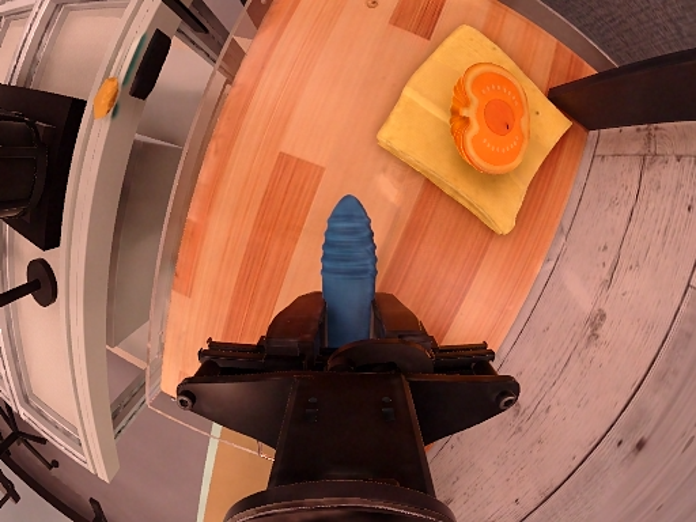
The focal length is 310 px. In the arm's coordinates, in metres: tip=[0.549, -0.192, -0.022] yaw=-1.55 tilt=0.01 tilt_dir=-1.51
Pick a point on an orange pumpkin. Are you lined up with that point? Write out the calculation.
Orange pumpkin: pixel (492, 123)
Going straight down, the gripper lands at: (347, 275)
Gap right in the picture: about 0.077 m
Gap up in the picture: about 0.093 m
Picture right, in the arm's axes = (cos(yaw), sin(yaw)) = (cos(-1.55), sin(-1.55)) = (0.021, -1.000)
Picture up, in the arm's axes = (-sin(yaw), cos(yaw)) = (1.000, 0.021)
Move = gap right * picture right + gap up * picture up = 0.077 * (0.021, -1.000) + 0.093 * (1.000, 0.021) = (0.095, -0.075) m
Target = tip + move = (0.549, -0.192) + (0.095, -0.075) = (0.644, -0.267) m
Length of the move = sqrt(0.095^2 + (-0.075)^2) = 0.121 m
Lined up (within 0.02 m)? 0.121 >= 0.02, so no
